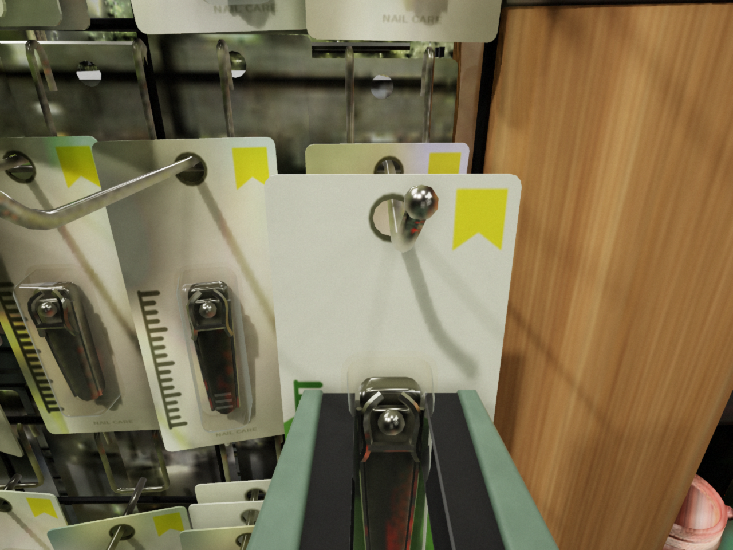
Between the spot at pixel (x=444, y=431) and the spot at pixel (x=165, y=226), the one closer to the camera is the spot at pixel (x=444, y=431).
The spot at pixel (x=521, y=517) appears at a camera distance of 2.9 in.
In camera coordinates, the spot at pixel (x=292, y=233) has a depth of 3.7 in.
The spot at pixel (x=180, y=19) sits 4.5 in from the camera.
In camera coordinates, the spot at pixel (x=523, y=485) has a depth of 3.1 in.
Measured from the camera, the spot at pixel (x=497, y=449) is 3.4 in away.
